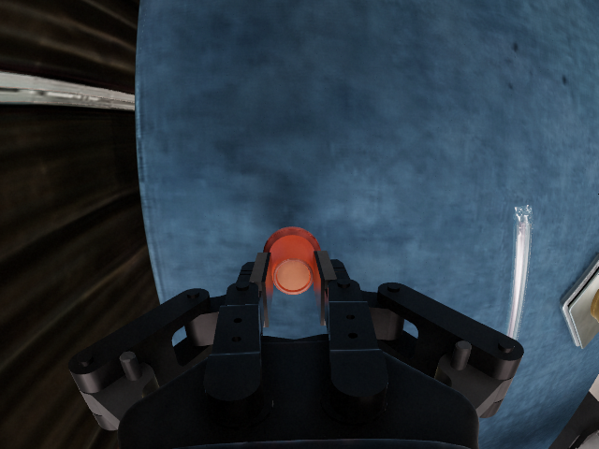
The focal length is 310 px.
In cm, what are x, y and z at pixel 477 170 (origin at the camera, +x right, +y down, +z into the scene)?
(13.2, -4.0, 20.0)

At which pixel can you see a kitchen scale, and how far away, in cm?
(574,300), 22.1 cm

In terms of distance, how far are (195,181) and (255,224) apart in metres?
0.051

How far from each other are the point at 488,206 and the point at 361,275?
0.113 metres

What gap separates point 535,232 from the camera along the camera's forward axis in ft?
0.706

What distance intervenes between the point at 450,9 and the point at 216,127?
0.614 ft

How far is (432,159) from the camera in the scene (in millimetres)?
198

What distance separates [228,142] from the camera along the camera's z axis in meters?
0.193

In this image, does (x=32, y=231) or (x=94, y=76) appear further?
(x=94, y=76)

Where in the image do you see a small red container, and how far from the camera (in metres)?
[294,258], 0.147 metres

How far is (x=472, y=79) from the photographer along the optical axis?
0.594 feet

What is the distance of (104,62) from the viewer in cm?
37.0

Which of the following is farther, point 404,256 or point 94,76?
point 94,76

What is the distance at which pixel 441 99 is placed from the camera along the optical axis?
0.610ft

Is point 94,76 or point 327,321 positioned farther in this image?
point 94,76

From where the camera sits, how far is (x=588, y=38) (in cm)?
16.1

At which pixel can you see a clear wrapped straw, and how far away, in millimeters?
(520, 274), 215 millimeters

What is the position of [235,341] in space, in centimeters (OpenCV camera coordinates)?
(-1.7, 3.1, 7.7)

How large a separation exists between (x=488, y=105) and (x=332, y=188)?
0.133 m

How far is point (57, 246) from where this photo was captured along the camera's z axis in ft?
0.928
